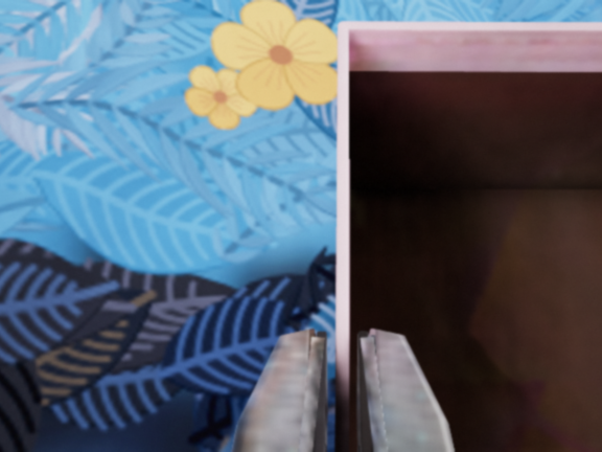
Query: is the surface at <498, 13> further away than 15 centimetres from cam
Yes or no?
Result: Yes.
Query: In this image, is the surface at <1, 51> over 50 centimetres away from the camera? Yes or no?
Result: No.
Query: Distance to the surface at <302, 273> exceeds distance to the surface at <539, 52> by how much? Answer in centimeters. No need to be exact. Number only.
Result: 9
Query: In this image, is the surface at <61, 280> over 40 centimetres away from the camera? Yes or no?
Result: No.
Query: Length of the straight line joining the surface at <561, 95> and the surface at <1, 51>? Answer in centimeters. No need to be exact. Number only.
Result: 18
